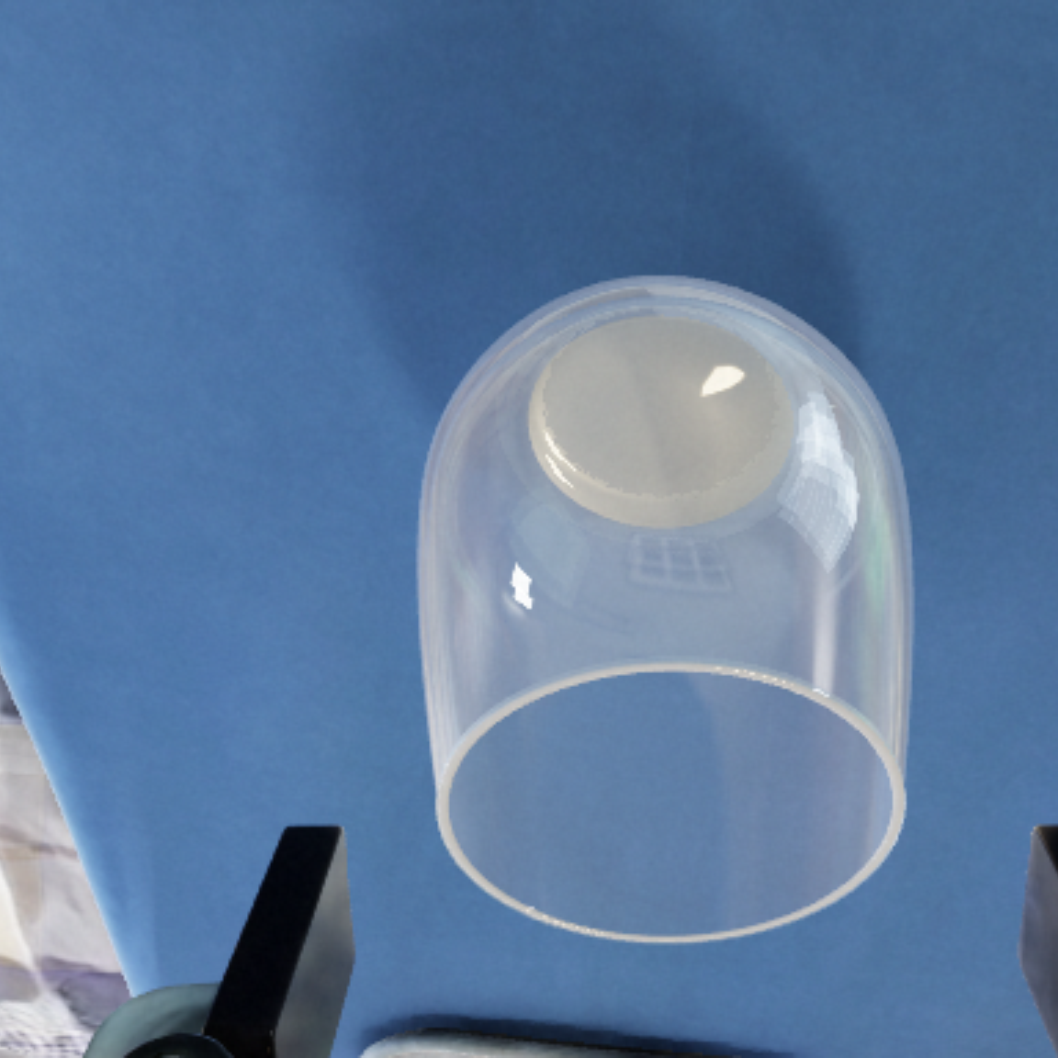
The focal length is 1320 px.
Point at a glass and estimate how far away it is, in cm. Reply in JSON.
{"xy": [692, 635], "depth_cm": 17.7}
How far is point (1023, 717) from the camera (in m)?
0.331
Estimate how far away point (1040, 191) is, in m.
0.238
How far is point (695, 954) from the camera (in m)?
0.413
